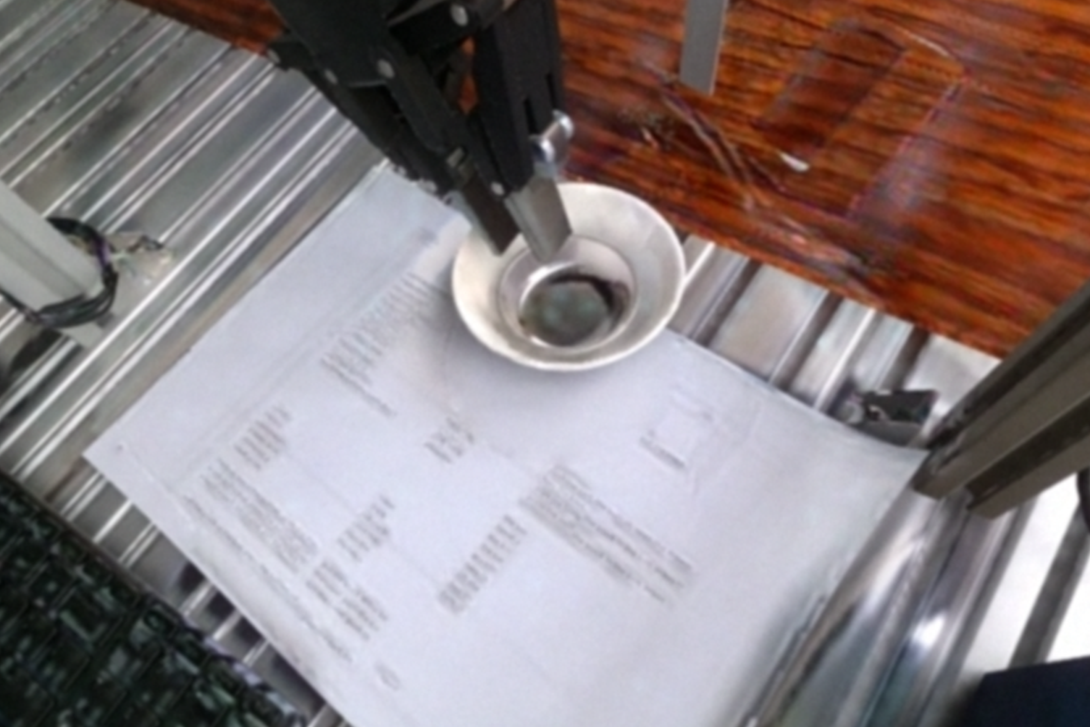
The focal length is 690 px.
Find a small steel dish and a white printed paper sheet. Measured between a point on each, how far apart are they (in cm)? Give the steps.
Small steel dish: pixel (532, 304), depth ≈ 32.4 cm
White printed paper sheet: pixel (448, 613), depth ≈ 27.6 cm
Offset in the image plane ≈ 13.8 cm
Depth offset = 32.4 - 27.6 = 4.8 cm
Distance = √(offset in the image plane² + depth offset²) = √(13.8² + 4.8²) = 14.6 cm
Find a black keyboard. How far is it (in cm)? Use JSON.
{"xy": [2, 689], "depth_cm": 27.0}
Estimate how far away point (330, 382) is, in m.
0.327
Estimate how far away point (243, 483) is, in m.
0.311
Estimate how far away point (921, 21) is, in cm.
37.7
